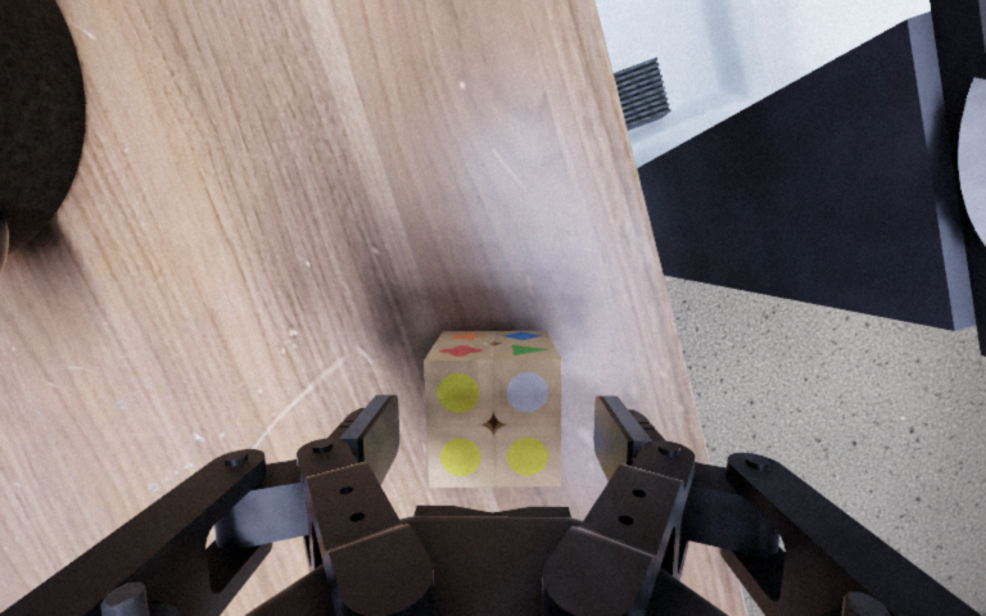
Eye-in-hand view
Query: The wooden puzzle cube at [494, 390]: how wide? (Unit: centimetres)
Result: About 4.9 centimeters across.
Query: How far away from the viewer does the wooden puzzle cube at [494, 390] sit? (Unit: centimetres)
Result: 14.9 centimeters from the camera.
